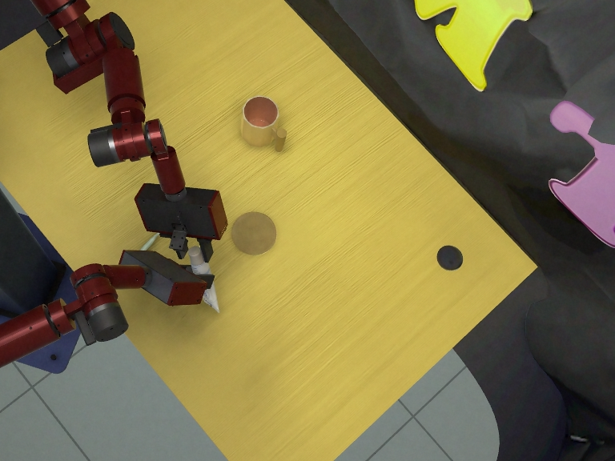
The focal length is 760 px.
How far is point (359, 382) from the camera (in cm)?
159.4
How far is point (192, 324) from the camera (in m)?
1.59
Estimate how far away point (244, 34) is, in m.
1.83
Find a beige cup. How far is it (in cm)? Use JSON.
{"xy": [255, 110], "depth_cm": 171.7}
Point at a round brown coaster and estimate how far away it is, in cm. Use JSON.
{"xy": [253, 234], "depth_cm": 166.7}
